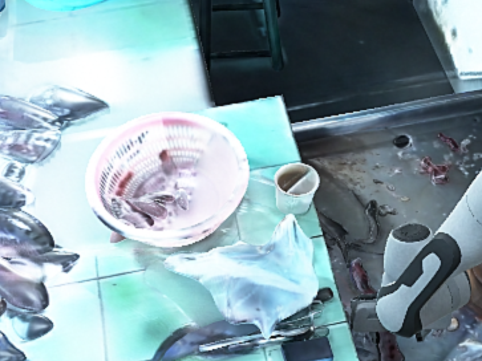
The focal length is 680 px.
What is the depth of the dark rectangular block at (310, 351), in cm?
126.1
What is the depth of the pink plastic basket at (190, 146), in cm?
143.0
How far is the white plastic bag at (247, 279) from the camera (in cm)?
133.9
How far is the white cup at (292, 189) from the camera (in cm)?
134.3
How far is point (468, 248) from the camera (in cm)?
103.2
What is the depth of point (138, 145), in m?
1.47
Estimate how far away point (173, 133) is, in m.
1.48
